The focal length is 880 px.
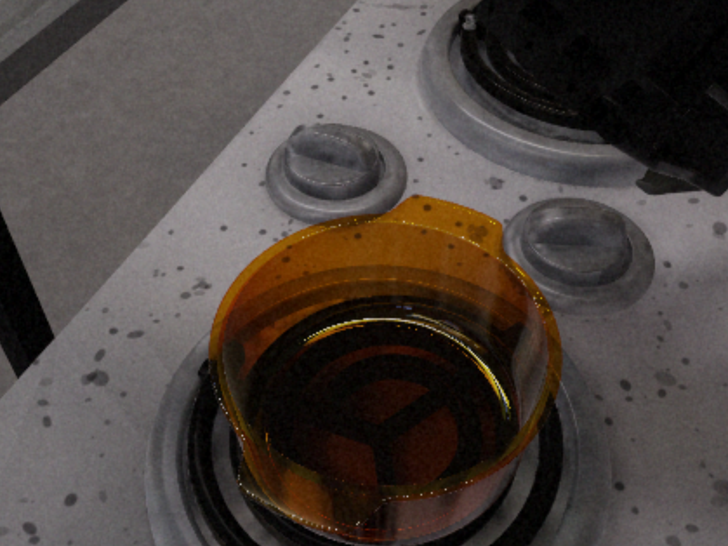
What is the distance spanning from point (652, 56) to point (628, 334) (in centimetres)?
12.6

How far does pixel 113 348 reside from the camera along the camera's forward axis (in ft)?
0.935

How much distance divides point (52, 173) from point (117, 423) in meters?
1.043

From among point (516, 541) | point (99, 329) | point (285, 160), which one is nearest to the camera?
point (516, 541)

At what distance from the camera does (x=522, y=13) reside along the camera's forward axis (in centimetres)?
21.8

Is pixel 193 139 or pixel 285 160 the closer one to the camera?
pixel 285 160

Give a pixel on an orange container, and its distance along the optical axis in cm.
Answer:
(365, 406), 24.6 cm

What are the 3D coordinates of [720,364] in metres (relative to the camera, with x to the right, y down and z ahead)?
(0.114, 0.029, 0.282)

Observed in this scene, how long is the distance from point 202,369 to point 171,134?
1075 millimetres

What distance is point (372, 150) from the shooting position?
1.063 ft

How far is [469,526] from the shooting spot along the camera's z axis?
22.6cm

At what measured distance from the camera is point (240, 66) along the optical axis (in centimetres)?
139.3

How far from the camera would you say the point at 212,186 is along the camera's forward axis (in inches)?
13.19

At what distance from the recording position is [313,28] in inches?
57.64

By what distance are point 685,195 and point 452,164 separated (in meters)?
0.089

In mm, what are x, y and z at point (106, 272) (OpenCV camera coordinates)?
(-322, -1, 1110)

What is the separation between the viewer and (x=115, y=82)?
1.365 meters

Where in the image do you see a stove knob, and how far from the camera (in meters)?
(579, 249), 0.299 meters

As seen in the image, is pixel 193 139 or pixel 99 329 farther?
pixel 193 139
